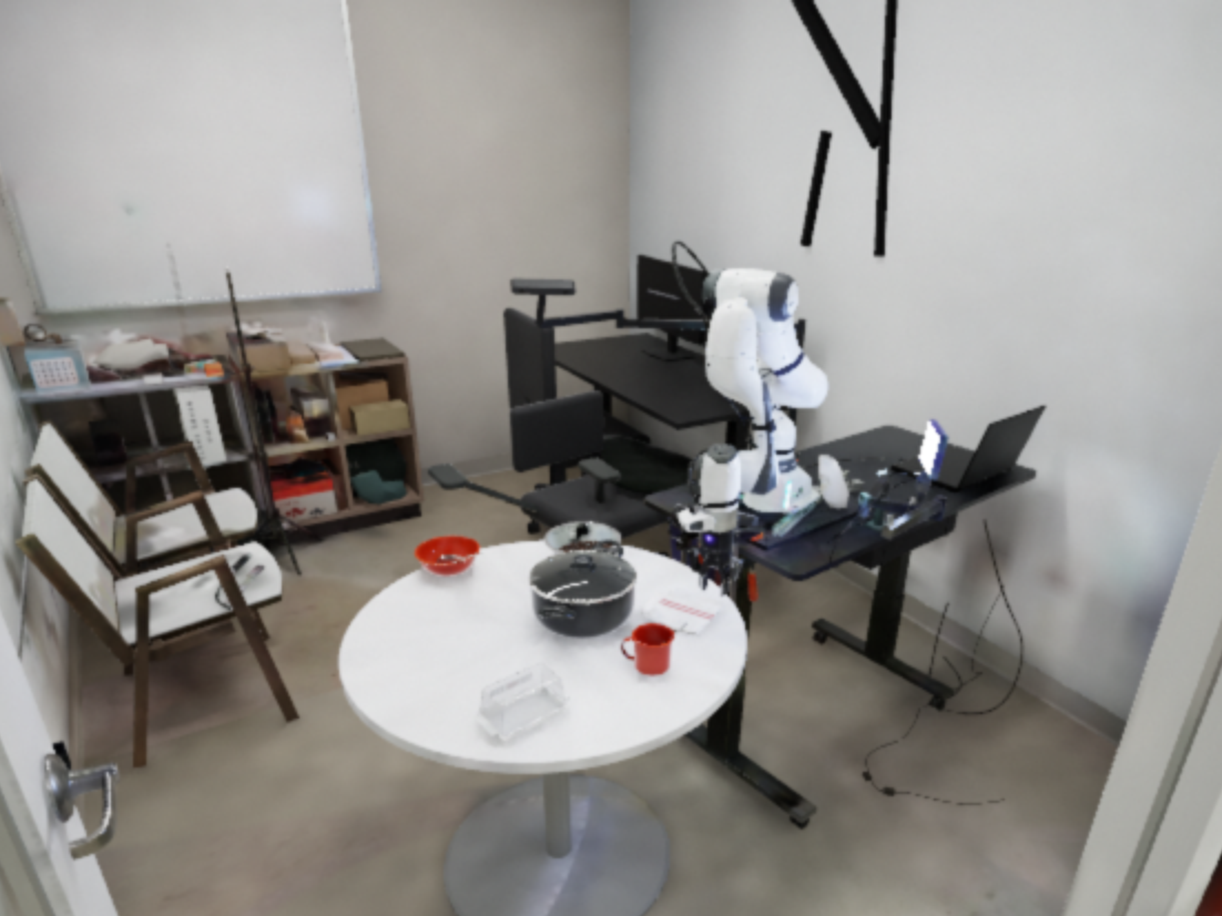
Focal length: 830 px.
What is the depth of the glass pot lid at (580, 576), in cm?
191.3
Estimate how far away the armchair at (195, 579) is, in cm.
273.0
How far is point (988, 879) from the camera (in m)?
2.22
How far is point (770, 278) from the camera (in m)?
1.78
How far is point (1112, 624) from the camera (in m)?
2.66
